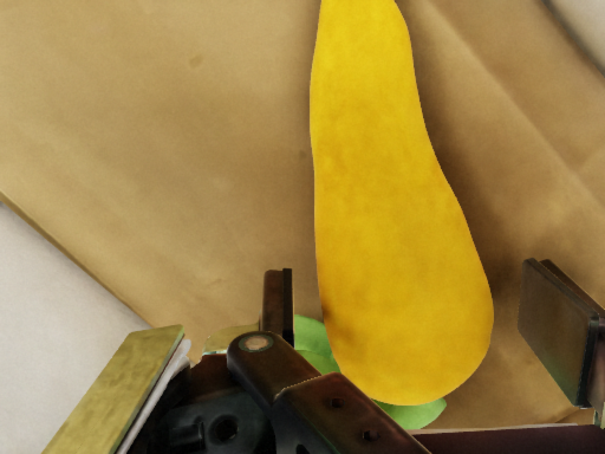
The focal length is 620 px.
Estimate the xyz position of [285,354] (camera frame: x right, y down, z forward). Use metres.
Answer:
(-0.003, 0.024, 0.116)

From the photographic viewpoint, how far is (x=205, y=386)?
0.117 meters

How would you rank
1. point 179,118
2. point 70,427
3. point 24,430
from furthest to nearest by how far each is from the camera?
1. point 179,118
2. point 24,430
3. point 70,427

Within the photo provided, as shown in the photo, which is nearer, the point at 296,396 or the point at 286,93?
the point at 296,396

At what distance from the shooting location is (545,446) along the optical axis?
94 mm

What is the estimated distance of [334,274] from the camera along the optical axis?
147mm

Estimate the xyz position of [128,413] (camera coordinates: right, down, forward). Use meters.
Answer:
(-0.026, 0.028, 0.094)

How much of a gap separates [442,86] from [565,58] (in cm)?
2.9

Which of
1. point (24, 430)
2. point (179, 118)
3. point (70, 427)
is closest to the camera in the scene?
point (70, 427)

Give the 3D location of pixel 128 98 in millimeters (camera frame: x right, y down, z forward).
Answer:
(-47, -35, 169)

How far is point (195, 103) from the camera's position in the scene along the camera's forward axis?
16.6 cm

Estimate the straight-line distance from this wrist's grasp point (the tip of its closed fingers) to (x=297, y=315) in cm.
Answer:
3.7

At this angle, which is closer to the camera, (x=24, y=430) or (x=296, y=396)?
(x=296, y=396)

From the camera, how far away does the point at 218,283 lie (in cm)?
19.3

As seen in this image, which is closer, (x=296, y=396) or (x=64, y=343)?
(x=296, y=396)

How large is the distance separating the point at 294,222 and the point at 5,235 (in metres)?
0.086

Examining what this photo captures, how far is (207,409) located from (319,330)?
80 mm

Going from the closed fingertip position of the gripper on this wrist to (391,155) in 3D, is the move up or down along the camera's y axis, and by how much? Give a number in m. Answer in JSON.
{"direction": "up", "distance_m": 0.033}

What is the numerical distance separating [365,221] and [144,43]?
75 millimetres

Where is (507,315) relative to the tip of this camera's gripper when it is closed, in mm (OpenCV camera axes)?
(30, 8, 5)

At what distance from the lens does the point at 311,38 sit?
155 millimetres

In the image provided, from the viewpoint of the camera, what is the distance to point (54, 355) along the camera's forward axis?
0.167 m

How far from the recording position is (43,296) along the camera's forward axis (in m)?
0.179

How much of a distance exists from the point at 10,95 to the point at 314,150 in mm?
92

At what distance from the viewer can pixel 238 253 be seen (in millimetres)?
186

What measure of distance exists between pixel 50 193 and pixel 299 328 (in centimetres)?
8.6

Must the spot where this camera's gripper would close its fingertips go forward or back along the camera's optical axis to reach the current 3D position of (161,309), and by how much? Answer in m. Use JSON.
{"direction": "forward", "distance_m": 0.031}
